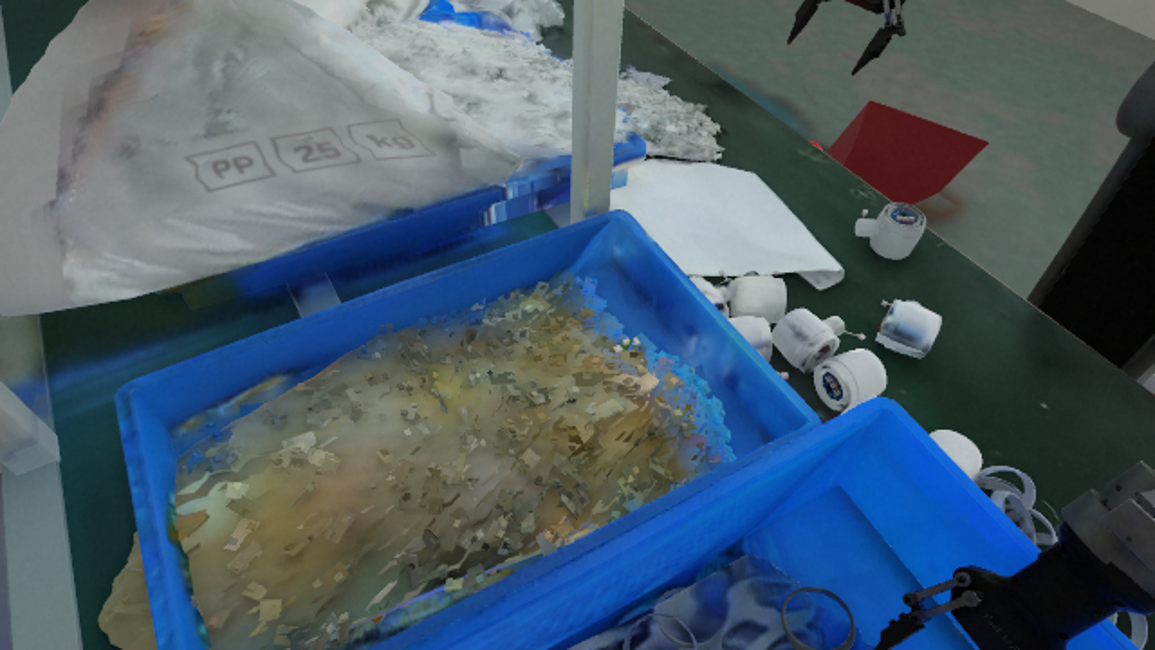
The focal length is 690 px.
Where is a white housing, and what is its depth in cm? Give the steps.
Position in the image: (800, 345)
Edge pixels: (781, 353), (839, 317)
Apparent span = sqrt((839 - 781)^2 + (353 - 317)^2) = 68 px
Actual span ≈ 8.3 cm
Depth = focal length * actual span / apparent span = 690 * 8.3 / 68 = 84.2 cm
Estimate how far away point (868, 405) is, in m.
0.62
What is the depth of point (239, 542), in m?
0.62
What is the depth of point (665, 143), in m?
1.06
